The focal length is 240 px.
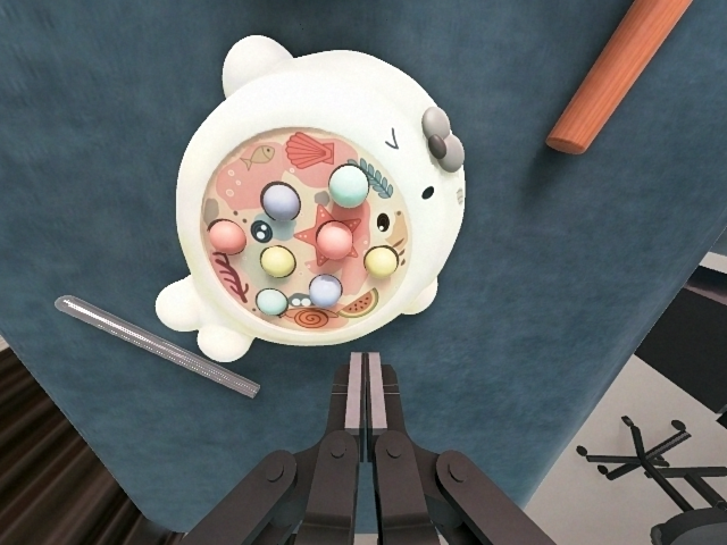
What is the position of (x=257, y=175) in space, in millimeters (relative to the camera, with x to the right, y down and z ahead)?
(-63, -58, 142)

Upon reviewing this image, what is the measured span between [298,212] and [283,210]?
11 mm

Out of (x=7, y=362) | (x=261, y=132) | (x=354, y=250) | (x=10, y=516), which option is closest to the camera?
(x=261, y=132)

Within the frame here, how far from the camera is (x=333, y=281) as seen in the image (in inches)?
6.68

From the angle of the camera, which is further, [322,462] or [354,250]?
[354,250]

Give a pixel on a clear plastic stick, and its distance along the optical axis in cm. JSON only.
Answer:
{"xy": [75, 308], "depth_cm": 22.3}

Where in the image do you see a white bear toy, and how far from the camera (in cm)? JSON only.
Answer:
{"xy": [341, 194], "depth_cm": 13.0}

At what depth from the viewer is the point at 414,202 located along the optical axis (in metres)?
0.150

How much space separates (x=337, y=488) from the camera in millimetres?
67

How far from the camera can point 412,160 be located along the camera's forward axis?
5.63 inches

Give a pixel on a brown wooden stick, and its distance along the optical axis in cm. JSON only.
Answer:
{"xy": [619, 59], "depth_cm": 14.1}

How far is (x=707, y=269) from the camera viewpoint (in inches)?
16.89

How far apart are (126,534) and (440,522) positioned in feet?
2.170

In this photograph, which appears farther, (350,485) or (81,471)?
(81,471)

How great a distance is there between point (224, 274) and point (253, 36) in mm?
144

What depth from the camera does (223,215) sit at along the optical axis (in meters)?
0.152

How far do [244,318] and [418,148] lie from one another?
0.559ft

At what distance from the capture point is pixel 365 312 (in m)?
0.187

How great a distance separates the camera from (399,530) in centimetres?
5.7

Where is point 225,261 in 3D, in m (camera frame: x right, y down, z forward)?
(-0.096, -0.007, 0.166)
